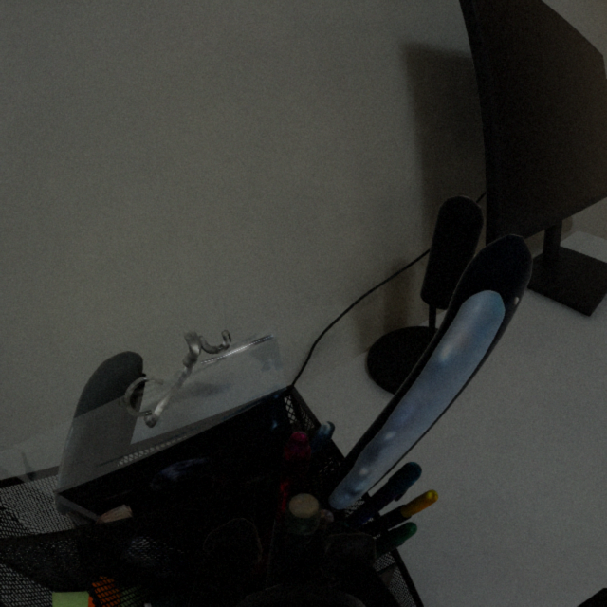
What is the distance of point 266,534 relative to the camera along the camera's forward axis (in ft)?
0.393

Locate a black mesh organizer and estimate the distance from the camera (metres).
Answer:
(163, 582), 0.125 metres

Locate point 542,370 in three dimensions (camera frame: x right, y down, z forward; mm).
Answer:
(257, 72, 265)

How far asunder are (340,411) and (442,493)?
128mm

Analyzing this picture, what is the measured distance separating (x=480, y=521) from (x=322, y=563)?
6.71 inches

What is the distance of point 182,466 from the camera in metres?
0.103

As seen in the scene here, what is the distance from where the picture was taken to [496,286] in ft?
0.192

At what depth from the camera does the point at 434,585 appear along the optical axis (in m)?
0.132

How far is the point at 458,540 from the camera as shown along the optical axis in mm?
156

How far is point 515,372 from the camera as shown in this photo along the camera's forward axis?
10.85 inches

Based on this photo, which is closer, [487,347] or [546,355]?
[487,347]

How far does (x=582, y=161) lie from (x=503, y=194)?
10.98 inches

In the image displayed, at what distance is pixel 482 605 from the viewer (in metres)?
0.108

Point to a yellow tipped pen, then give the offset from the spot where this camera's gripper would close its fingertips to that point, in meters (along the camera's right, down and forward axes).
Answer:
[422,503], offset (0.043, -0.011, -0.008)

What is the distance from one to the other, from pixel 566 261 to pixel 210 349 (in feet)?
2.024

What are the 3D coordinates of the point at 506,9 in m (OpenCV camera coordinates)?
(0.207, -0.298, 0.169)

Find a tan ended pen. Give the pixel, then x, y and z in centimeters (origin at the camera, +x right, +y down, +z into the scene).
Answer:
(303, 504), at (0.0, 6.6, 8.9)

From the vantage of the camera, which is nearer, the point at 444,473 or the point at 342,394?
the point at 444,473

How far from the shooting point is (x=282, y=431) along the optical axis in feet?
0.396

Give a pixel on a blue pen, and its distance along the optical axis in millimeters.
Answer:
[394,492], 83 millimeters

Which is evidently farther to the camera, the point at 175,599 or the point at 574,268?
the point at 574,268
